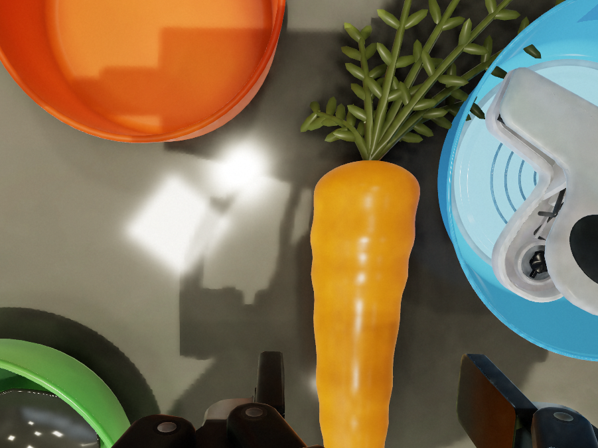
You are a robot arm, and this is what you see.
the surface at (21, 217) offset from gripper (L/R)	12.8 cm to the left
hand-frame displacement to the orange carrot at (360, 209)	0.2 cm to the left, 5.2 cm up and 1.4 cm forward
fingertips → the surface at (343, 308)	2.3 cm
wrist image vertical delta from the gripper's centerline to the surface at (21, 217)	4.4 cm up
